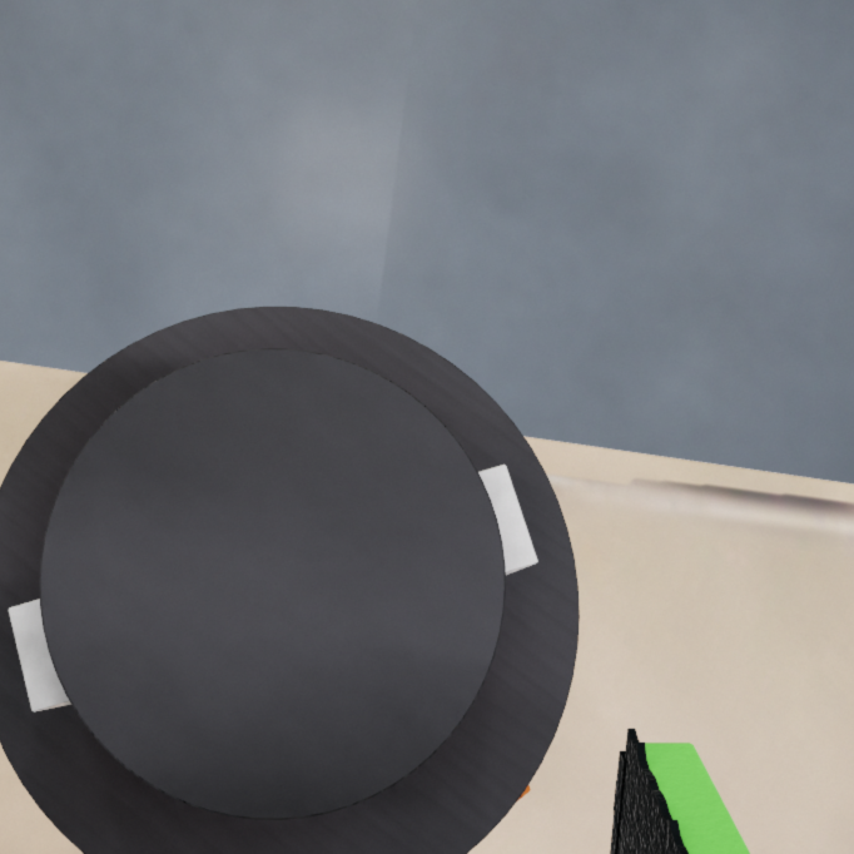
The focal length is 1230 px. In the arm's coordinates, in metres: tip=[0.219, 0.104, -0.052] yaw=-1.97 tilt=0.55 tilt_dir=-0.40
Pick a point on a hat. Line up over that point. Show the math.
Hat: pixel (402, 631)
Spot straight below the gripper: (254, 749)
Offset right in the picture ≈ 0.021 m
Offset up in the picture ≈ 0.017 m
Picture right, in the arm's axes = (cos(yaw), sin(yaw)) = (cos(-1.97), sin(-1.97)) = (-0.389, -0.921)
Picture up, in the arm's axes = (-sin(yaw), cos(yaw)) = (0.921, -0.389)
Move = offset right × picture right + offset up × picture up = 0.021 × (-0.389, -0.921) + 0.017 × (0.921, -0.389) = (0.007, -0.026) m
New position = tip + move = (0.219, 0.104) + (0.007, -0.026) = (0.226, 0.078) m
Length of the move = √(0.007² + (-0.026)²) = 0.027 m
Already lined up (within 0.02 m)? 0.027 ≥ 0.02, so no
